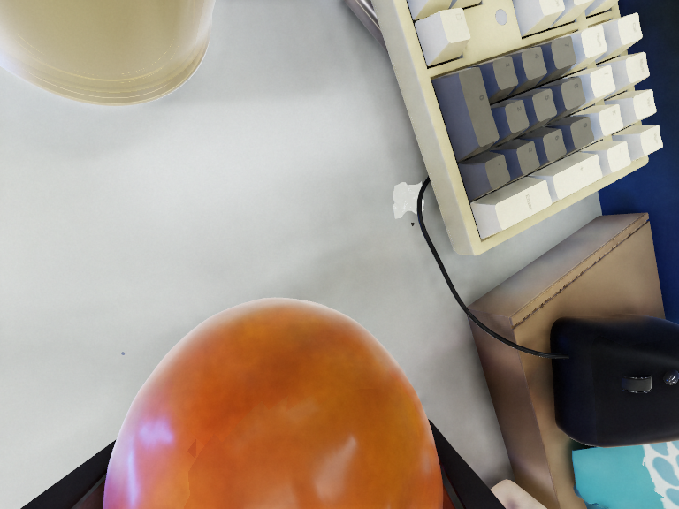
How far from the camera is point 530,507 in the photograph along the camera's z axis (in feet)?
0.631

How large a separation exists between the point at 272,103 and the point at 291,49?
27 millimetres

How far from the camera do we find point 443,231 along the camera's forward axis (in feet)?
0.649

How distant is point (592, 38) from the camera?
162 millimetres

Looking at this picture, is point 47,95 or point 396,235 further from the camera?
point 396,235

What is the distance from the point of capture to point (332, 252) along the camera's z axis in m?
0.165

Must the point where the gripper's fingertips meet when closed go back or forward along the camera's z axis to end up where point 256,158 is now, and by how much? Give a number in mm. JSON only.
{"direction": "forward", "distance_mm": 48}

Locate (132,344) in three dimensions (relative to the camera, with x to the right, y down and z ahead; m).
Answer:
(-0.078, 0.034, 0.127)

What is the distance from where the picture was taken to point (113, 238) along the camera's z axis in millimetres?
124

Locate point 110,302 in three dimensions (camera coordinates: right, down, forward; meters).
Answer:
(-0.083, 0.018, 0.124)

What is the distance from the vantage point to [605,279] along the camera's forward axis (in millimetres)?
220

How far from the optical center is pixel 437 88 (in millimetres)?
147

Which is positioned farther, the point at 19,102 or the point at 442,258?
the point at 442,258

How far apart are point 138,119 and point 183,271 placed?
59 millimetres

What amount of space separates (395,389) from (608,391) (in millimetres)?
171

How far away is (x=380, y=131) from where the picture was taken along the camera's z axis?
0.176 meters

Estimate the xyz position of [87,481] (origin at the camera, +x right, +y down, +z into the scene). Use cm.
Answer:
(-5.4, 4.9, 7.4)

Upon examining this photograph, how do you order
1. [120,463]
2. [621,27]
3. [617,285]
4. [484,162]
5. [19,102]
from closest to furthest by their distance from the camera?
1. [120,463]
2. [19,102]
3. [484,162]
4. [621,27]
5. [617,285]

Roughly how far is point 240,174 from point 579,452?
0.237 m

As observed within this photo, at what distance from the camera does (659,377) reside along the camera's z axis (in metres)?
0.170

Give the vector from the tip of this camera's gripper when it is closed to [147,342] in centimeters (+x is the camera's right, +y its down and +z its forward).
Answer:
(-5.9, -2.0, 3.0)

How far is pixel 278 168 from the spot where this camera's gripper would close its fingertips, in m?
0.106

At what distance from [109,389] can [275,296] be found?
6.9cm

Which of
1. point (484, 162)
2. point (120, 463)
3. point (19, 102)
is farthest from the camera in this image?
point (484, 162)

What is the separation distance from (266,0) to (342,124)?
60 mm

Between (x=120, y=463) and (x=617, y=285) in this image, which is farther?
(x=617, y=285)

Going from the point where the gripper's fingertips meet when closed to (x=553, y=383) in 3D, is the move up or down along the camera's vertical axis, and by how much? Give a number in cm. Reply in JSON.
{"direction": "down", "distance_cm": 1.9}
